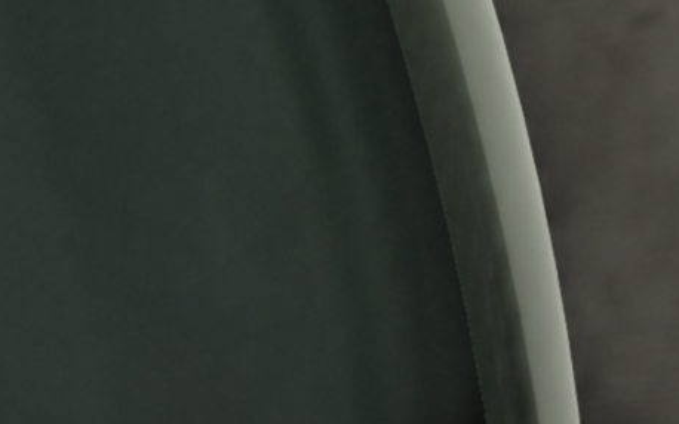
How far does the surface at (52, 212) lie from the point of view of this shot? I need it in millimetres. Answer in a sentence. The surface at (52, 212) sits about 126mm away.
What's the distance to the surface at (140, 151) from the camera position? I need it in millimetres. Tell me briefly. Around 122mm.
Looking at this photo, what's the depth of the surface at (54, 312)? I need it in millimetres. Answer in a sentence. Its depth is about 127mm.
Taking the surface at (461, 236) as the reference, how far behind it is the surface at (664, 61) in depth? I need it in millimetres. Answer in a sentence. The gap is 44mm.
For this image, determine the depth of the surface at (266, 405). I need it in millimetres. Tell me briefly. Approximately 121mm.
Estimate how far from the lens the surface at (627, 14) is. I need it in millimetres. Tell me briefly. Maybe 120mm.
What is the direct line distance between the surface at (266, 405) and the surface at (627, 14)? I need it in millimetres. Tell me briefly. Looks like 36mm.
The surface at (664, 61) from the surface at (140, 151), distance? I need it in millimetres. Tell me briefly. Straight line: 36mm.
